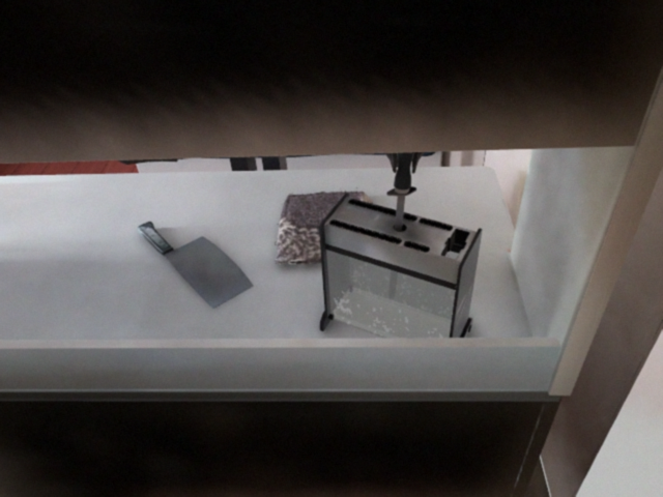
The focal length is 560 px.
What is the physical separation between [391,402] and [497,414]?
0.166 metres

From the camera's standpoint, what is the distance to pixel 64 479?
3.451 feet

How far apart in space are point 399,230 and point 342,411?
0.304m

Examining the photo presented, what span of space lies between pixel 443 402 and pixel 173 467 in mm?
504

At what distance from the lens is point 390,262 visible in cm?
76.1

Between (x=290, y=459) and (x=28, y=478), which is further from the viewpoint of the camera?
(x=28, y=478)

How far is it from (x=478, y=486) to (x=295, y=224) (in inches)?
22.93

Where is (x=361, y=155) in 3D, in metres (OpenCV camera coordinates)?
(0.117, -0.368, 2.238)

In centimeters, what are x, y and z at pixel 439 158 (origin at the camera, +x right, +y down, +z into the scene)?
(42.9, -35.5, 223.6)

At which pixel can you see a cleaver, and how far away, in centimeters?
[194,267], 102.4 centimeters

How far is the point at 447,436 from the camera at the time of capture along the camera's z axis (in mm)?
908

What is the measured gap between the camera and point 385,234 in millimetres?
754

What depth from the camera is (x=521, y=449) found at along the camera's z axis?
92.8 centimetres

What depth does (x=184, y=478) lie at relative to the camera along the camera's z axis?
103.4 cm

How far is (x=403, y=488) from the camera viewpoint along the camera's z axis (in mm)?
1031

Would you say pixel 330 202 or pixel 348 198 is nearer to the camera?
pixel 348 198

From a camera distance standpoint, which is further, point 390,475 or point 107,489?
point 107,489

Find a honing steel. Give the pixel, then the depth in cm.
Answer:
(403, 165), 69.7 cm

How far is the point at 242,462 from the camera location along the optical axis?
98.6 cm
